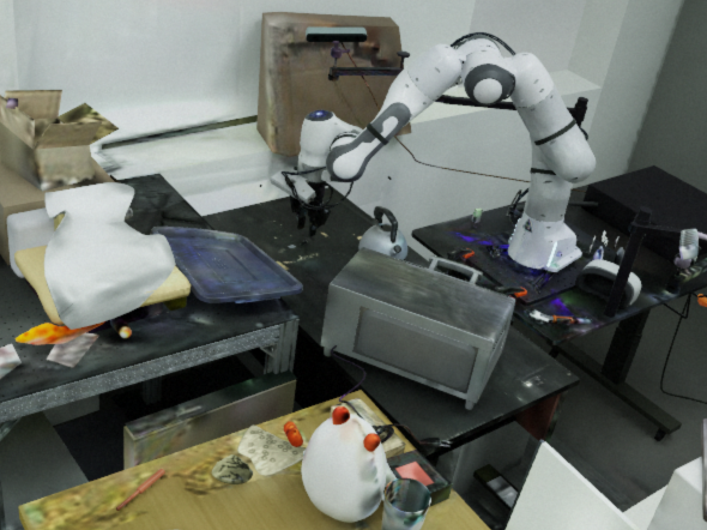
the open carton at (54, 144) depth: 2.16 m
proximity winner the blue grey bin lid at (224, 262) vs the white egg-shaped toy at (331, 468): the white egg-shaped toy
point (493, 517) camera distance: 2.83 m
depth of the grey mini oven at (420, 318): 2.01 m
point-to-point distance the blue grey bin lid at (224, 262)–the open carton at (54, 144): 0.47 m
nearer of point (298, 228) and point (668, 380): point (298, 228)
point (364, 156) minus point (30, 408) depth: 0.44 m
